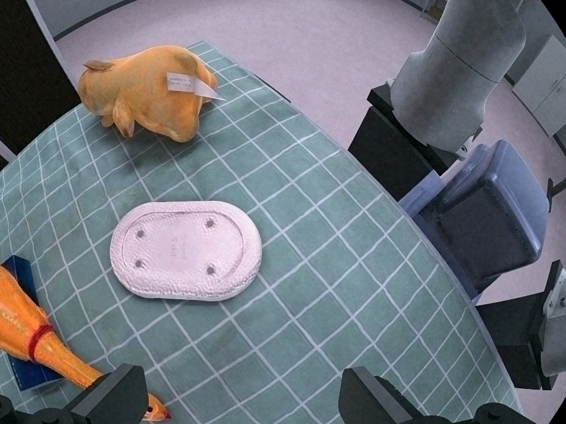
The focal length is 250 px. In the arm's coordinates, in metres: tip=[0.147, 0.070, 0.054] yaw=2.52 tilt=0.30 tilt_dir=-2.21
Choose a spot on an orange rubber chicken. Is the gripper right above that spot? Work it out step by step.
Orange rubber chicken: at (15, 319)
Where the gripper would land: (247, 344)
Error right in the picture ~ -0.222 m
Error up in the picture ~ -0.004 m
Picture right, in the arm's axes = (cos(yaw), sin(yaw)) = (cos(2.52), sin(2.52)) = (-0.813, 0.582)
Picture up, in the arm's axes = (-sin(yaw), cos(yaw)) = (-0.582, -0.813)
Move = error right * picture right + error up * picture up = -0.222 * (-0.813, 0.582) + (-0.004) * (-0.582, -0.813) = (0.183, -0.126) m
Goal = tip + move = (0.147, 0.070) + (0.183, -0.126) = (0.330, -0.056) m
Distance to move = sqrt(0.183**2 + (-0.126)**2) = 0.222 m
Lined up (within 0.02 m)? 0.222 >= 0.02, so no
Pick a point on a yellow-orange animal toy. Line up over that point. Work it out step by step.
Yellow-orange animal toy: at (158, 75)
Where the gripper would land: (247, 344)
Error right in the picture ~ -0.094 m
Error up in the picture ~ 0.253 m
Picture right, in the arm's axes = (cos(yaw), sin(yaw)) = (cos(2.52), sin(2.52)) = (-0.813, 0.582)
Picture up, in the arm's axes = (-sin(yaw), cos(yaw)) = (-0.582, -0.813)
Move = error right * picture right + error up * picture up = -0.094 * (-0.813, 0.582) + 0.253 * (-0.582, -0.813) = (-0.071, -0.260) m
Goal = tip + move = (0.147, 0.070) + (-0.071, -0.260) = (0.076, -0.190) m
Distance to move = sqrt((-0.071)**2 + (-0.260)**2) = 0.270 m
Lined up to begin with (within 0.02 m)? 0.270 >= 0.02, so no
